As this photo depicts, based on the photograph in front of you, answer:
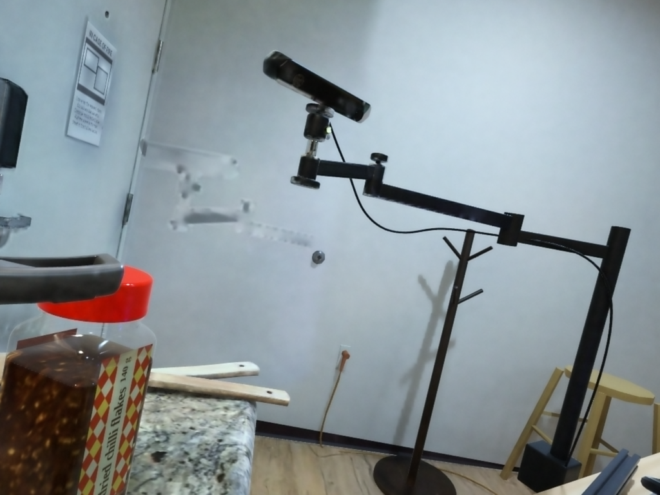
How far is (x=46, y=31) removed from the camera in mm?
938

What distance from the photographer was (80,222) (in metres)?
1.303

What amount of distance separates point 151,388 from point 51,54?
94.5 cm

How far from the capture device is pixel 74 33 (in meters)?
1.048

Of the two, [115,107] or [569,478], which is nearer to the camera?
[569,478]

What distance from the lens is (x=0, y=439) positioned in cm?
21.6

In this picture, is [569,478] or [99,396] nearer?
[99,396]

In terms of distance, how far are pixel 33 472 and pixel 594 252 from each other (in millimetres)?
687

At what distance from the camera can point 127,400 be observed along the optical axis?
0.779ft

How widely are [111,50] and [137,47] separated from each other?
0.215m

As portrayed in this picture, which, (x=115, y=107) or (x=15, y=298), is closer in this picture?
(x=15, y=298)

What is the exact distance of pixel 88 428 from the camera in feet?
0.698

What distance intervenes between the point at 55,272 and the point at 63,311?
103 mm

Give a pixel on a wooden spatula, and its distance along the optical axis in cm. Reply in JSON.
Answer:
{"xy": [156, 381], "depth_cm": 40.7}

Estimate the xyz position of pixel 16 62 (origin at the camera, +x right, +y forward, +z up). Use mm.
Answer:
(-655, 862, 386)

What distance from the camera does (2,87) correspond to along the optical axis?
0.799 metres

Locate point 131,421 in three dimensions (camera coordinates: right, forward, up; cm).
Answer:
(-11.8, 24.5, -10.4)

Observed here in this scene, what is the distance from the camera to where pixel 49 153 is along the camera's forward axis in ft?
3.448
